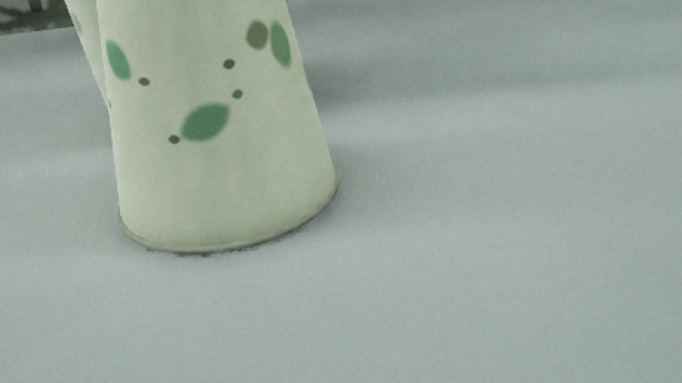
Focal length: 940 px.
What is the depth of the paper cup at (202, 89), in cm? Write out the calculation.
Actual size: about 6.0 cm
Edges: (108, 98), (308, 79)
Size in pixels = sqrt((308 - 108)^2 + (98 - 79)^2) = 201 px
Depth = focal length * actual size / size in pixels = 940 * 6.0 / 201 = 28.1 cm
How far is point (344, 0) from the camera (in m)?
0.49
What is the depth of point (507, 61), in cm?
38.1
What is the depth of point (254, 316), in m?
0.25
